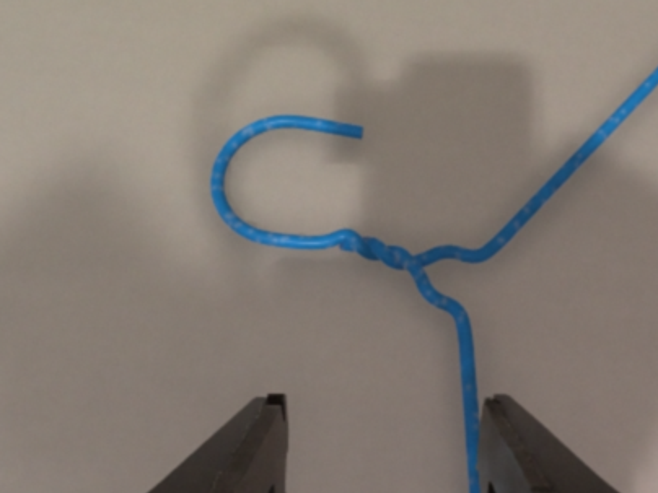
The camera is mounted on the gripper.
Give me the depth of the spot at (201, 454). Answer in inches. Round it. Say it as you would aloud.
three inches

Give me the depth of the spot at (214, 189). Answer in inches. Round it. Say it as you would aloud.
seven inches

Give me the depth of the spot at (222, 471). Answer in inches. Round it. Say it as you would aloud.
three inches

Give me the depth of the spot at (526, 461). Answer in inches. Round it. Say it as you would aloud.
three inches

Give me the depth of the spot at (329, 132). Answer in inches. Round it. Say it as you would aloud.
seven inches

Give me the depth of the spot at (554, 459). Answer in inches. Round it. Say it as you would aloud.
three inches

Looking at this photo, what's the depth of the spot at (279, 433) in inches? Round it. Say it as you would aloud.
four inches

